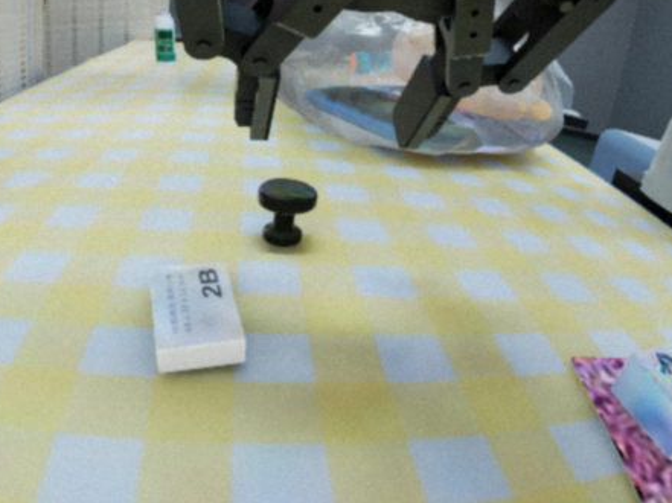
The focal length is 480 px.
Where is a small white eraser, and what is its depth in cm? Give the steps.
Pixel: (188, 304)
Edges: (154, 320), (237, 312)
Apparent span = sqrt((237 - 154)^2 + (320 - 312)^2) = 83 px
Real span ≈ 3.1 cm
Depth = focal length * real span / apparent span = 480 * 3.1 / 83 = 17.9 cm
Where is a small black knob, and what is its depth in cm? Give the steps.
Pixel: (305, 200)
Edges: (288, 178), (288, 246)
Apparent span = 246 - 178 = 68 px
Real span ≈ 3.5 cm
Depth = focal length * real span / apparent span = 480 * 3.5 / 68 = 24.7 cm
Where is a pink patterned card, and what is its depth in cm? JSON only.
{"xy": [645, 465], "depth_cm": 13.8}
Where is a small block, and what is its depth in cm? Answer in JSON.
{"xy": [654, 389], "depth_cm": 14.8}
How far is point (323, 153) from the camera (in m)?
0.391
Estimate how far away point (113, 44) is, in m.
1.015
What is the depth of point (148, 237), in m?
0.235
